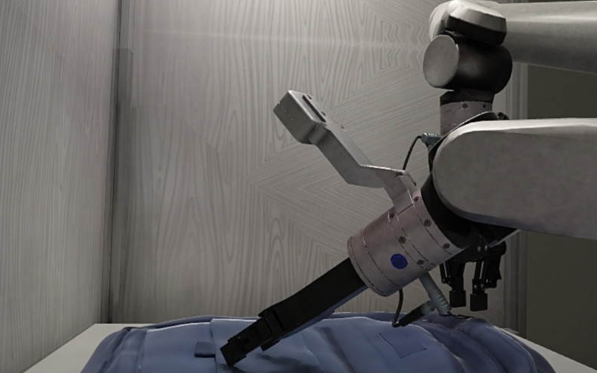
Q: Is pixel 431,37 in front of pixel 118,171, as seen from the camera? Answer yes or no.
A: Yes
Q: How far would I have to move to get from pixel 418,266 to pixel 575,159 in a straight line, in m? No need to be exact.
A: About 0.14 m
Q: depth from camera for pixel 175,333
I need it in m. No need to be exact.
A: About 0.61 m
Q: Between pixel 121,110 and pixel 592,7, which is at greater depth?
A: Pixel 121,110
Q: Compute the norm of the vector from pixel 431,37 to pixel 175,333. I need it in m. No need to be exact.
A: About 0.54 m
Q: How far into the scene is pixel 575,159, counting from the camera, in m? No need to be exact.
A: About 0.33 m
Q: What distance is pixel 418,266 from the camera at, in m? No need to be exact.
A: About 0.42 m
Q: Measure the straight-line distance from pixel 592,7 to pixel 118,171. I need it in m. No need to be exact.
A: About 0.86 m
